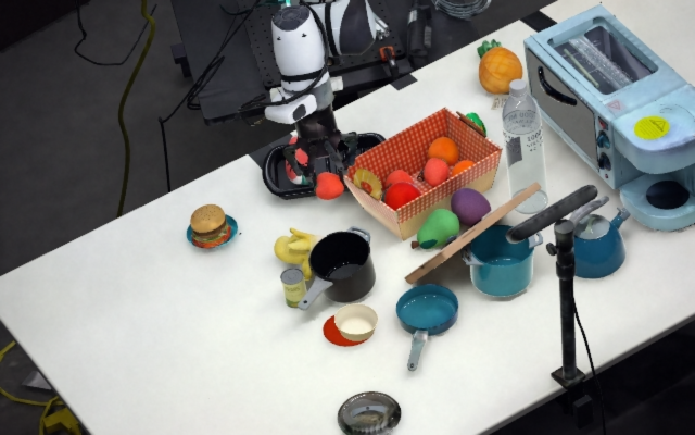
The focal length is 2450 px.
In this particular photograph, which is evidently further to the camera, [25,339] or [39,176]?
[39,176]

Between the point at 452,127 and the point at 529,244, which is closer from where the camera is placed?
the point at 529,244

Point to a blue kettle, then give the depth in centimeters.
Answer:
(592,258), 448.1 centimeters

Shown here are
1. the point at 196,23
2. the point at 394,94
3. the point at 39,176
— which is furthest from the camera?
the point at 39,176

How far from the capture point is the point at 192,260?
468.3 cm

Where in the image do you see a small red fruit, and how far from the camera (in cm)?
(326,186), 446.8 cm

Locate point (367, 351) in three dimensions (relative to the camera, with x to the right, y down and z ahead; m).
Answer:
(0.036, 0.244, 4.440)

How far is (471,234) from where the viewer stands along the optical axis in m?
4.438

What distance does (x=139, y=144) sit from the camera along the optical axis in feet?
20.275

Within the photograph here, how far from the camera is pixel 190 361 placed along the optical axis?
4.479m

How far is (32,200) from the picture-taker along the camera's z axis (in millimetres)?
6068

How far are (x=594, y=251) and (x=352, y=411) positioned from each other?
21.64 inches

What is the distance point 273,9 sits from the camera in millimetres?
5295

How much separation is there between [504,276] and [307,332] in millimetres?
376

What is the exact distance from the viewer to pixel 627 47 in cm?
469.9

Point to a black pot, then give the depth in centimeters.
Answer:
[336, 273], 458.8 centimeters

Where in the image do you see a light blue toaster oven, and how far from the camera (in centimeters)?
(640, 159), 447.6 centimeters

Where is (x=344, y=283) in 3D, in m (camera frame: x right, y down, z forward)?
(-0.005, 0.120, 4.484)

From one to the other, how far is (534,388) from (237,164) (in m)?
0.883

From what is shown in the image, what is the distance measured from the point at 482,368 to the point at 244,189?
707 millimetres

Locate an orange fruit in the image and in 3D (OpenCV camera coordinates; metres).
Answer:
[443, 145], at (0.187, -0.140, 4.747)

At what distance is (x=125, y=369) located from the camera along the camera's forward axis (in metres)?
4.485
